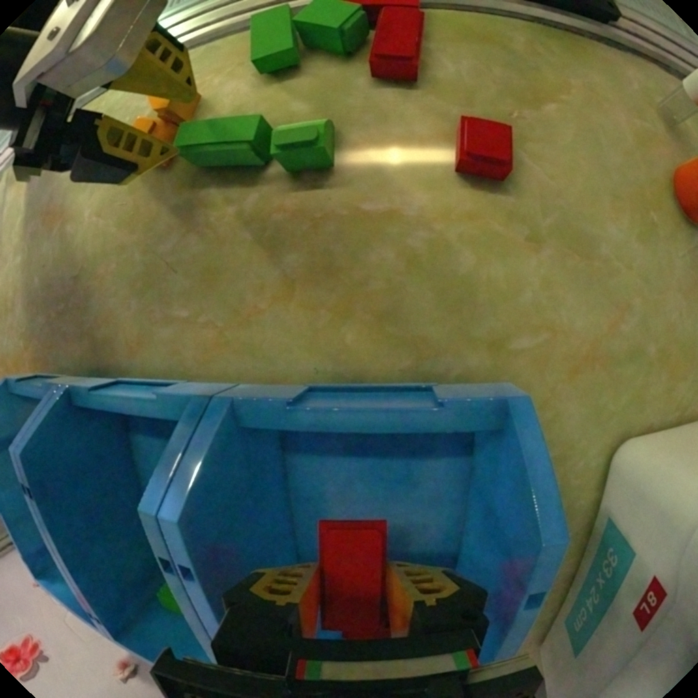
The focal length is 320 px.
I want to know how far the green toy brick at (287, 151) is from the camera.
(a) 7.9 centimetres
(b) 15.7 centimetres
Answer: b
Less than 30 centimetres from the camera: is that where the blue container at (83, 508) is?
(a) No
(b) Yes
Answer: b
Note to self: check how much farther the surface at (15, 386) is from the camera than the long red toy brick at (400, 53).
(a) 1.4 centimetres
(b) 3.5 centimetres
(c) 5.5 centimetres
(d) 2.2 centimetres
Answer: c
